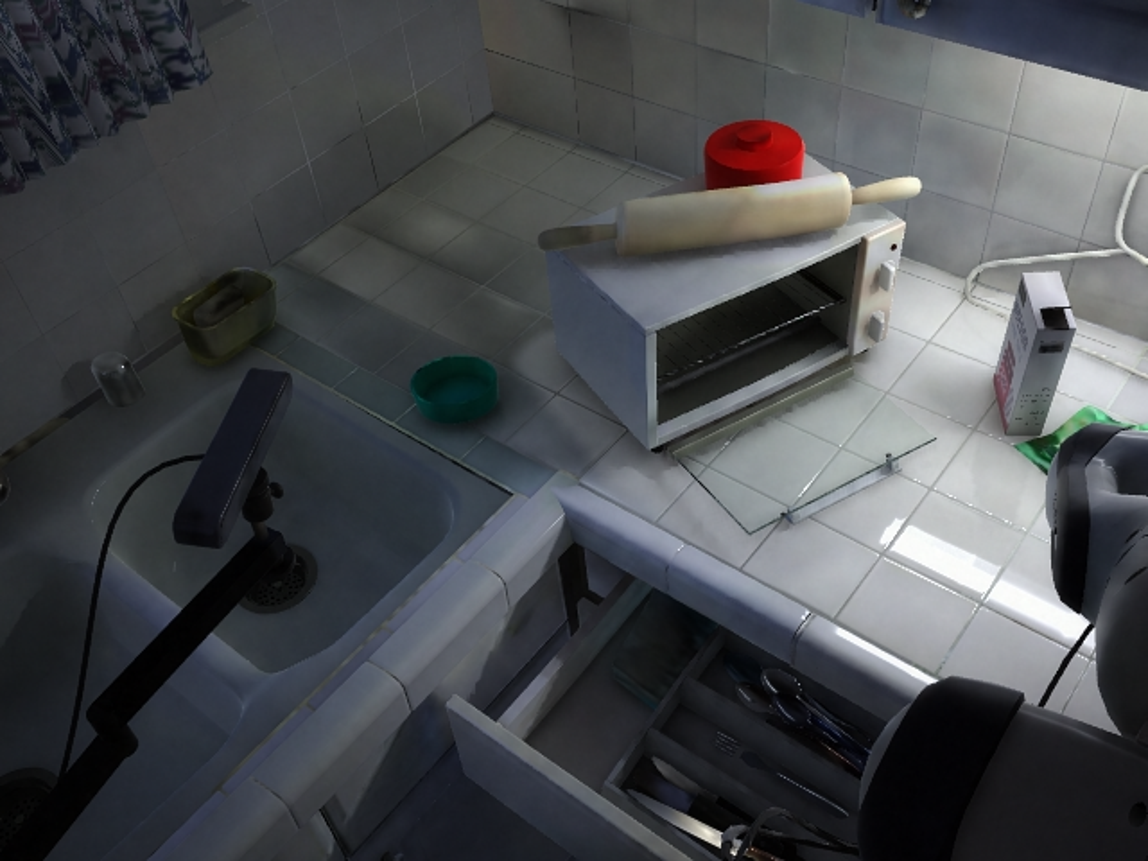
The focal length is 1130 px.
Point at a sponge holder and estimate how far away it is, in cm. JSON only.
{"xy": [230, 339], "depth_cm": 149.1}
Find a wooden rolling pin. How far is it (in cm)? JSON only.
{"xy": [752, 225], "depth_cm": 124.1}
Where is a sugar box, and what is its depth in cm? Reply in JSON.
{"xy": [1030, 390], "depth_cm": 125.4}
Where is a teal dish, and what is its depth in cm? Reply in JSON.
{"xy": [469, 375], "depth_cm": 143.7}
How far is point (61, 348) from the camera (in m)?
1.425
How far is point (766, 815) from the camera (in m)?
0.589
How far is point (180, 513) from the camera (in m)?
0.780
